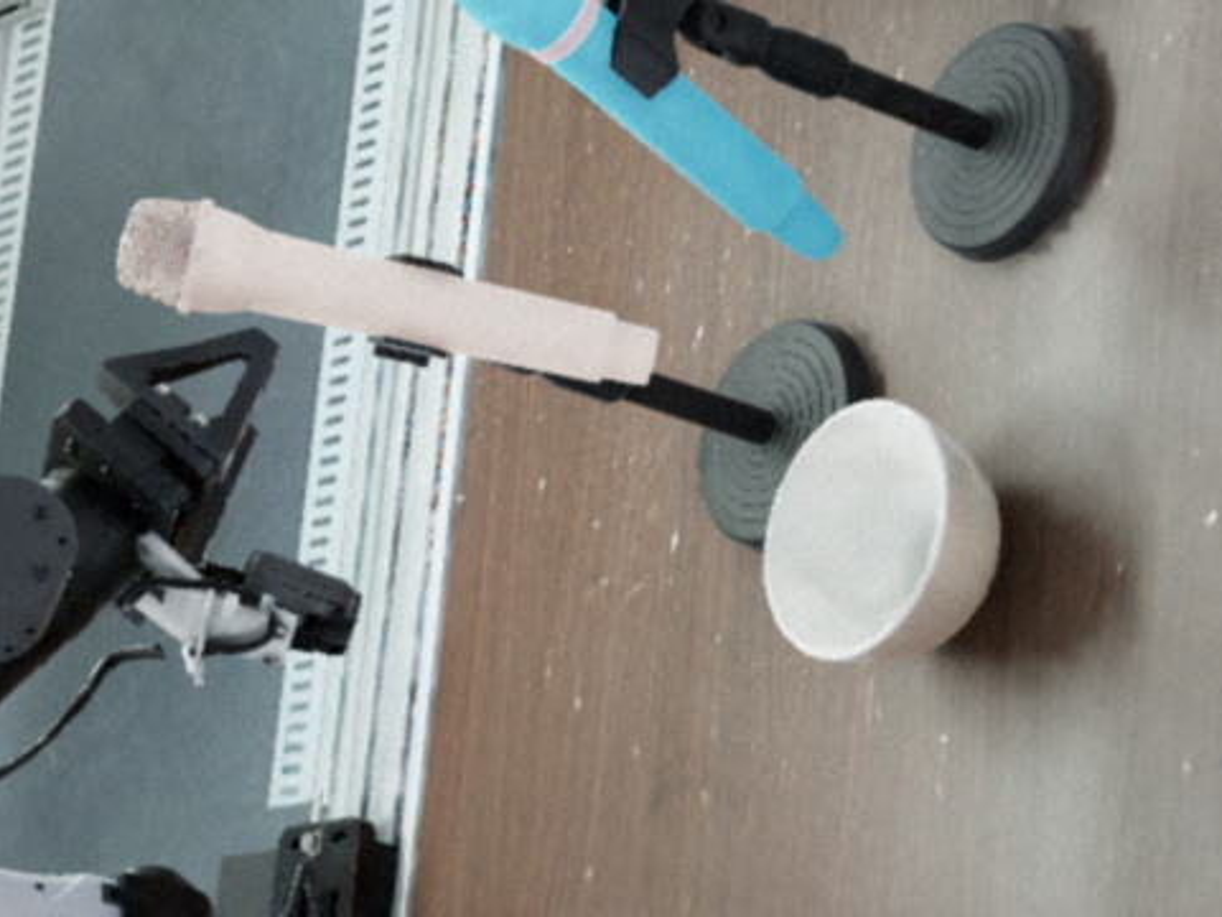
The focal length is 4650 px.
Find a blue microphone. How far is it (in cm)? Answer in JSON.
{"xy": [698, 146], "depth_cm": 197.9}
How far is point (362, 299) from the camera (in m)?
2.001
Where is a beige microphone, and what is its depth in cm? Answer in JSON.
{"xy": [255, 266], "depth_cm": 199.4}
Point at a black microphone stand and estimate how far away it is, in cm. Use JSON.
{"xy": [973, 126], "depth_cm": 208.5}
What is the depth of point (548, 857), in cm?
224.5
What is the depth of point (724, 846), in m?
2.145
